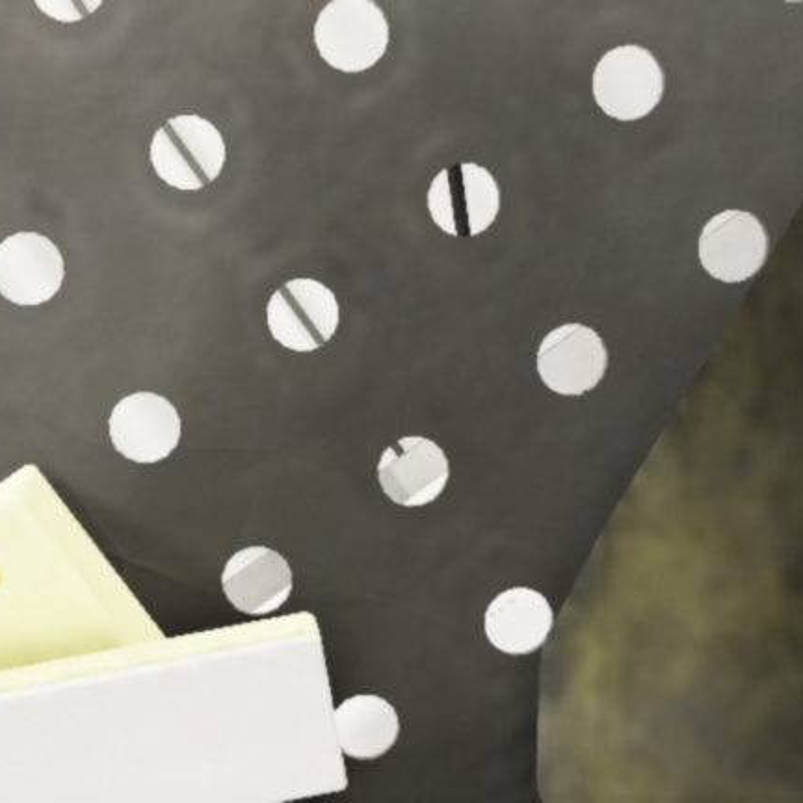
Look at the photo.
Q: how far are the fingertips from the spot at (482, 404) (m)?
0.036 meters
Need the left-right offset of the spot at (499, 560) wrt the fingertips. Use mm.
28 millimeters right
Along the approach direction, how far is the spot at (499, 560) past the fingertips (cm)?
1.2 centimeters
